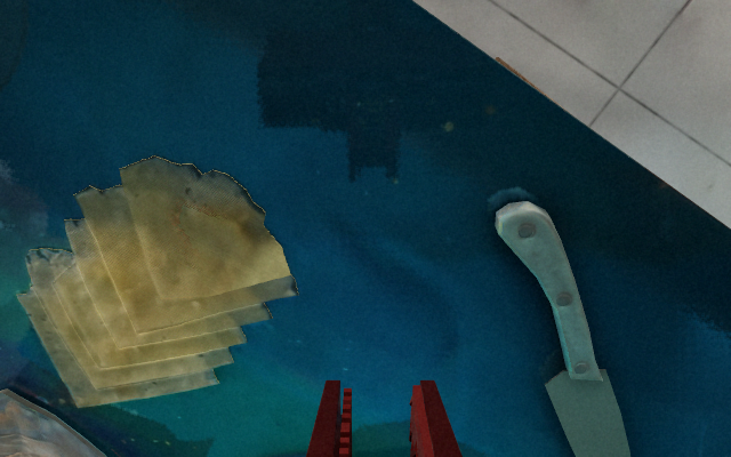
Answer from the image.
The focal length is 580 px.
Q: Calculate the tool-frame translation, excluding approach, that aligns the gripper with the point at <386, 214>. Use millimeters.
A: To line the gripper up with the point at <386, 214> in its own frame, it should move 5 mm right and 36 mm up.
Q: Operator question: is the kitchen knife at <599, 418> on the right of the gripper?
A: yes
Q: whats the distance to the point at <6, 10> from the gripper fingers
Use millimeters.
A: That's about 192 mm.
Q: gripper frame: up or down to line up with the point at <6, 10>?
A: In the gripper frame, pointing straight at the point at <6, 10> requires the gripper to move up.
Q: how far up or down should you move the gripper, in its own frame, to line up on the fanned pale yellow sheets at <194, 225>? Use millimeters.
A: It's 31 mm up.
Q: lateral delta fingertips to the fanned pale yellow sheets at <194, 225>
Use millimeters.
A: Just about 75 mm left.
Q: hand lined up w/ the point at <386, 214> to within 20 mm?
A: no
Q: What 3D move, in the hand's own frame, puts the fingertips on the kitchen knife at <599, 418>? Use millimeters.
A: Shift 108 mm right, 67 mm down and 110 mm forward.
